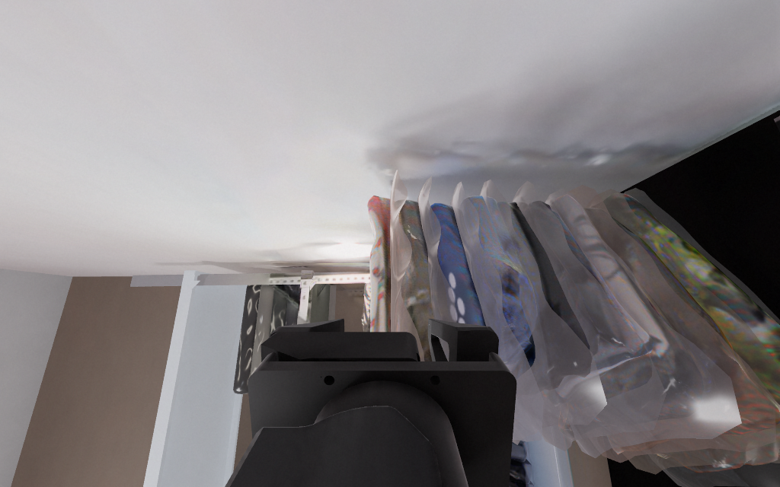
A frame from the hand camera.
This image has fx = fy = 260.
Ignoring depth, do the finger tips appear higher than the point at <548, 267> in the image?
no
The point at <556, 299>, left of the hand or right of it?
right
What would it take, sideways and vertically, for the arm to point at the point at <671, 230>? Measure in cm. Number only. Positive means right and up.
[30.7, 6.6]
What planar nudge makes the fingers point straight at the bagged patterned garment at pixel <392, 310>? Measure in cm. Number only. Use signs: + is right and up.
[0.5, 0.7]
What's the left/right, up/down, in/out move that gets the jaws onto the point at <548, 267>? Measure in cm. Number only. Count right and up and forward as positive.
[16.5, 3.0, 7.0]
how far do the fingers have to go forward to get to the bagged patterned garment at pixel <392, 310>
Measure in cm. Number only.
1.6
